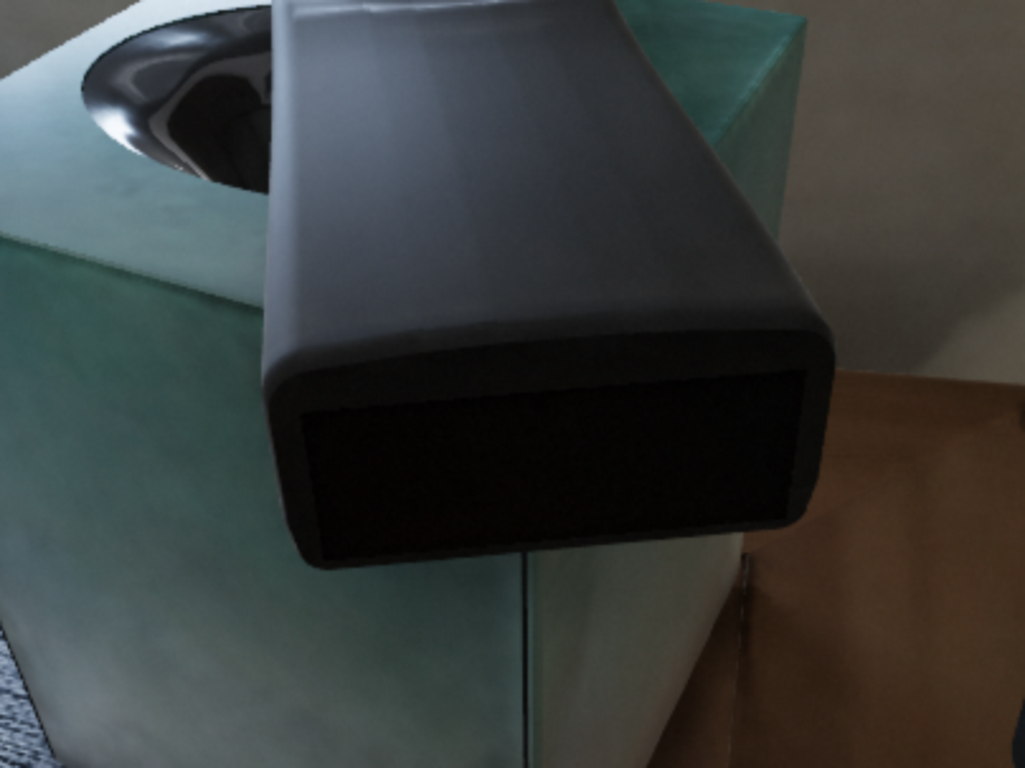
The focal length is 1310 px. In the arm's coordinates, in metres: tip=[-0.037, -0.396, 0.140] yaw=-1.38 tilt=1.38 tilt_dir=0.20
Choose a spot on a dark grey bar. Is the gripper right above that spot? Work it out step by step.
Dark grey bar: at (559, 201)
Going straight down, the gripper lands: below the picture
Offset right in the picture ≈ 0.007 m
Offset up in the picture ≈ 0.048 m
Picture right, in the arm's axes = (cos(yaw), sin(yaw)) = (cos(-1.38), sin(-1.38)) = (0.190, -0.982)
Picture up, in the arm's axes = (-sin(yaw), cos(yaw)) = (0.982, 0.190)
Move = offset right · picture right + offset up · picture up = 0.007 · (0.190, -0.982) + 0.048 · (0.982, 0.190) = (0.048, 0.002) m
New position = tip + move = (-0.037, -0.396) + (0.048, 0.002) = (0.011, -0.394) m
Length of the move = √(0.048² + 0.002²) = 0.048 m
Lined up (within 0.02 m)? 0.048 ≥ 0.02, so no
